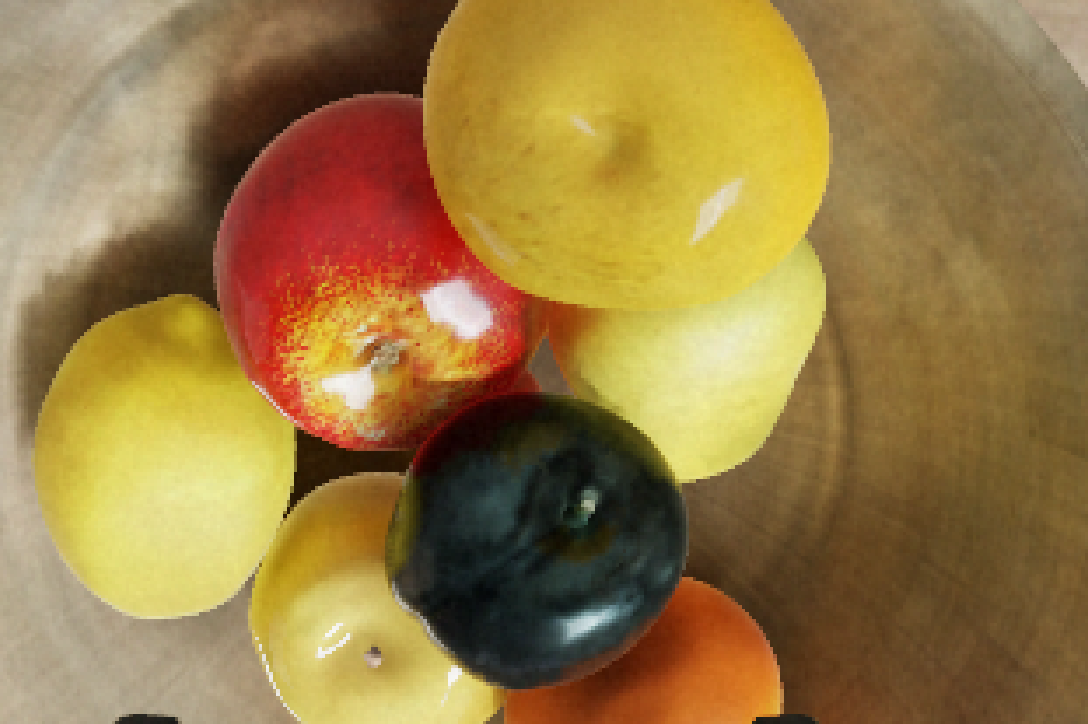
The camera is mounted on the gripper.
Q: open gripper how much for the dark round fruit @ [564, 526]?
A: Roughly 0.064 metres
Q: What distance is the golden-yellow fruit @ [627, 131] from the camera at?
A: Roughly 0.176 metres
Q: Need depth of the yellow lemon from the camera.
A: Roughly 0.241 metres
